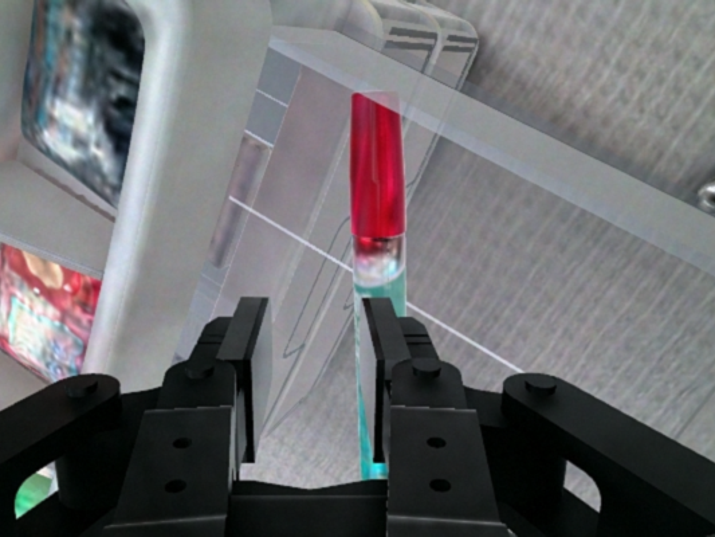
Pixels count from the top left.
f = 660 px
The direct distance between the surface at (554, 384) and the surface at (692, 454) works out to 0.9 in.
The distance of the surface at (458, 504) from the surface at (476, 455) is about 0.4 in.
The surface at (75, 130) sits 5.6 in from the camera.
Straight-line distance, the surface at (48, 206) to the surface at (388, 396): 3.7 in.
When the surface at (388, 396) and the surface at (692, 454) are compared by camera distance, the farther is the surface at (388, 396).
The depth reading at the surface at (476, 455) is 3.3 in.
